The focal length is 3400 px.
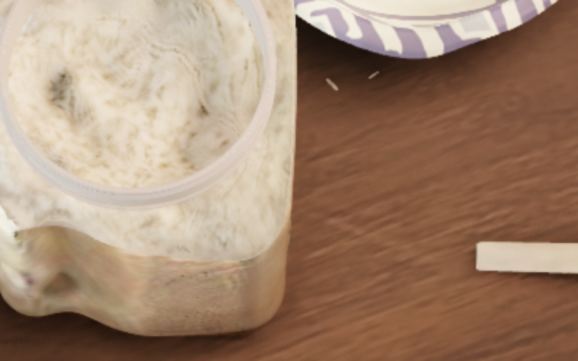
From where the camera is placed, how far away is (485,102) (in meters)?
1.227

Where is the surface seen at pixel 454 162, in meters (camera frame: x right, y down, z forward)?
(0.059, -0.007, 1.220)

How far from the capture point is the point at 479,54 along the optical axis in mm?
1232

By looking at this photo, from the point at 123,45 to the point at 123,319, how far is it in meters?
0.112

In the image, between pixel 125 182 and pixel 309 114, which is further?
pixel 309 114

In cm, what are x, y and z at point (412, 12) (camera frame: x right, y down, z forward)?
(4.5, -6.1, 123.1)

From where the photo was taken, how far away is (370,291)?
120.5 cm

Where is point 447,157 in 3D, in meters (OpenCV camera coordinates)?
(0.057, -0.008, 1.221)

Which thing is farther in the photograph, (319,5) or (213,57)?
(319,5)

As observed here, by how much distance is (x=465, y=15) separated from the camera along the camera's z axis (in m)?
1.224

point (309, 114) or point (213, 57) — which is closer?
point (213, 57)

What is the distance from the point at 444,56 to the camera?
1.232 meters

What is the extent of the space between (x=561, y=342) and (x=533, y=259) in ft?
0.101

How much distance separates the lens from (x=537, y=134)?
4.016ft

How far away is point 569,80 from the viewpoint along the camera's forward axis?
123.0cm

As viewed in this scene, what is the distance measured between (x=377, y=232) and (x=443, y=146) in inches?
1.58

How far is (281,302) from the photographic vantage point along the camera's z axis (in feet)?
3.922

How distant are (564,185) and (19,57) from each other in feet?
0.736

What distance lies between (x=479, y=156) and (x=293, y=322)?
0.299 ft

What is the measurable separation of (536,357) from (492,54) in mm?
113

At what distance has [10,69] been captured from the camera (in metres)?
1.097
